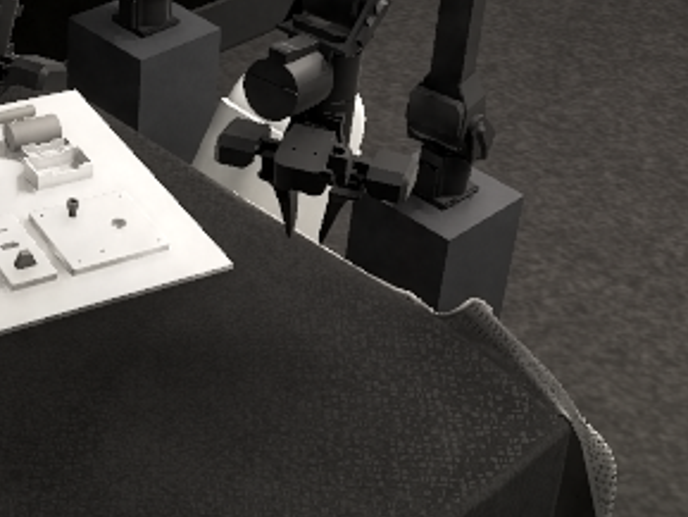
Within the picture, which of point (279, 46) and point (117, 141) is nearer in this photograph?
point (279, 46)

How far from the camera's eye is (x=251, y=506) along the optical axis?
1439 mm

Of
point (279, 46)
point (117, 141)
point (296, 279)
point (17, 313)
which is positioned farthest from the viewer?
point (117, 141)

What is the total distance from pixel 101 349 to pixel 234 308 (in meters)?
0.15

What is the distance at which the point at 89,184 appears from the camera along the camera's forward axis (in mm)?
1801

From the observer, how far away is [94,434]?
149.2cm

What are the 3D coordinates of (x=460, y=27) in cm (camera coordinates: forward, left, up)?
(171.3, -12.3, 24.3)

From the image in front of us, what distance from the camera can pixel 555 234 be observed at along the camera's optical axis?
10.640 ft

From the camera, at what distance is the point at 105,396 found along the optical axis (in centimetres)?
153.5

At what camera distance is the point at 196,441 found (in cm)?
149.8

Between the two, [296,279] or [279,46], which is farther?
[296,279]

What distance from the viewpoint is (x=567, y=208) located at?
3.32 meters

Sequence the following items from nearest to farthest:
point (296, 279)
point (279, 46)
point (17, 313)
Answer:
point (279, 46) < point (17, 313) < point (296, 279)

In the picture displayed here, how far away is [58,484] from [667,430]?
5.197ft

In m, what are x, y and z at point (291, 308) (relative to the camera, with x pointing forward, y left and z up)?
(1.673, 0.053, -0.051)

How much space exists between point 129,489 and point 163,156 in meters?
0.54

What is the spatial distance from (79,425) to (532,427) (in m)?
0.42

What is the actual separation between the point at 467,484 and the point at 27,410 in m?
0.41

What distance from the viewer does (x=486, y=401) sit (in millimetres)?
1583

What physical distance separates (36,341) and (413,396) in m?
0.36

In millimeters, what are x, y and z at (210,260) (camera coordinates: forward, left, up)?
(1712, 139, -2)

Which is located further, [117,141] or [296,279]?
[117,141]

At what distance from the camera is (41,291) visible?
1.64 metres
